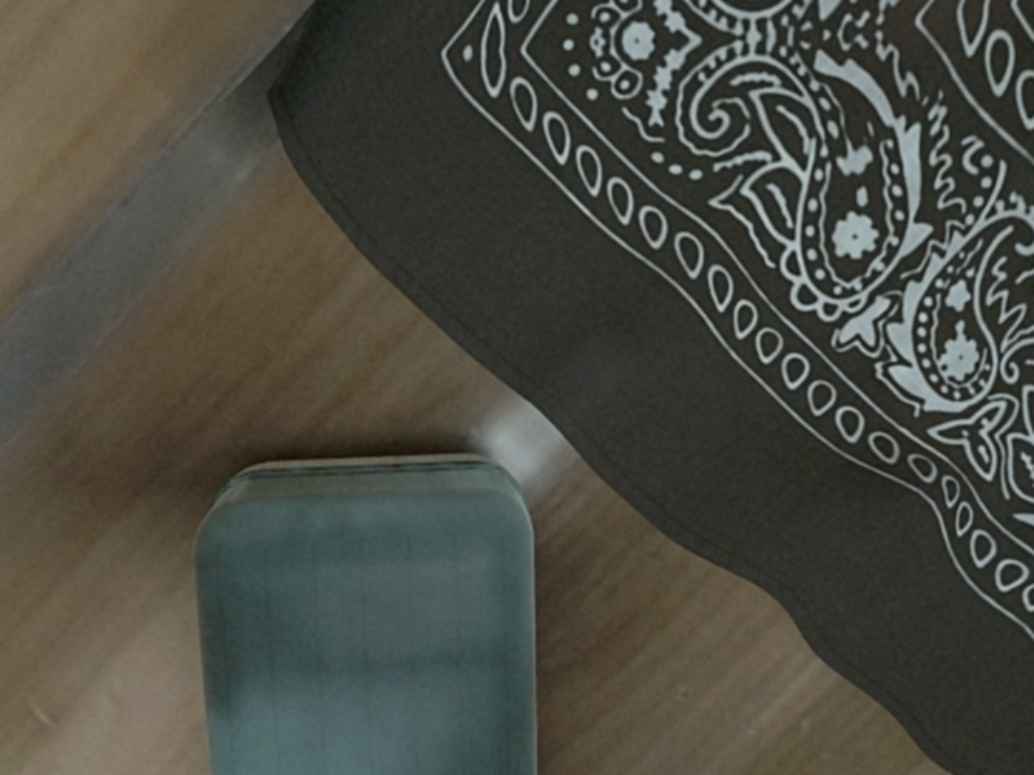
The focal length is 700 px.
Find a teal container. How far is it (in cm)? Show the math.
Location: (388, 604)
Opposite edges: (202, 678), (535, 670)
Span in pixels = sqrt((535 - 202)^2 + (678 - 670)^2) = 333 px
True span ≈ 6.9 cm
Distance from the camera = focal length * true span / span in pixels = 700 * 6.9 / 333 = 14.5 cm
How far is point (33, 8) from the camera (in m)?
0.168
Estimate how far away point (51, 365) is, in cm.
17.9
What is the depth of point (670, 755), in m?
0.201
